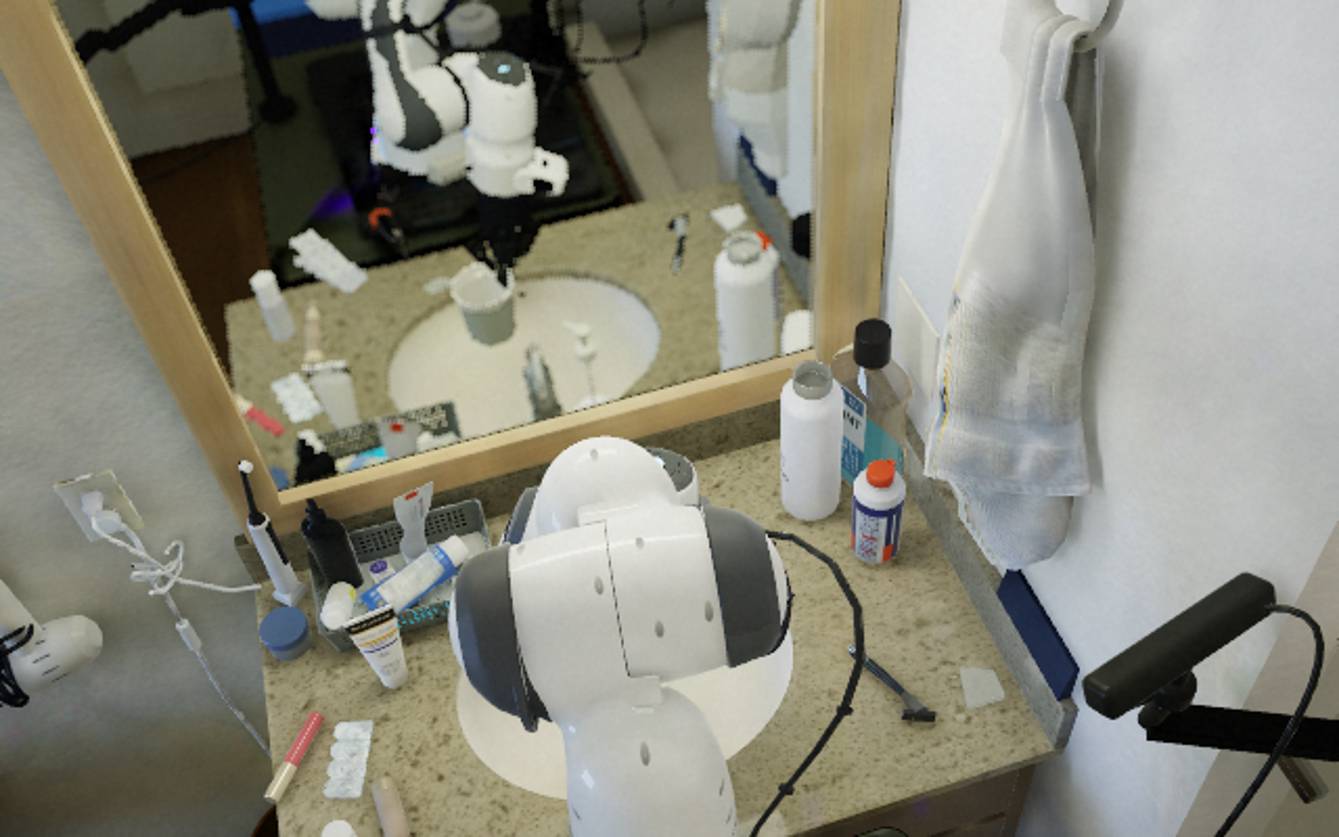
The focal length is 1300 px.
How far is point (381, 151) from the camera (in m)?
1.341
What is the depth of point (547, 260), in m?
1.507
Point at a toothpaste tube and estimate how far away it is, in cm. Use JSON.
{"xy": [415, 528], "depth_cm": 168.2}
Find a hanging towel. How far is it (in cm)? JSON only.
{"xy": [994, 342], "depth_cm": 122.1}
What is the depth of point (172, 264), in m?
1.364
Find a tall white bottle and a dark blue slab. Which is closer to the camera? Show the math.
Tall white bottle: at (800, 459), depth ≈ 164.9 cm
Dark blue slab: at (1047, 643), depth ≈ 145.2 cm
Depths: 145.2 < 164.9
Closer: dark blue slab
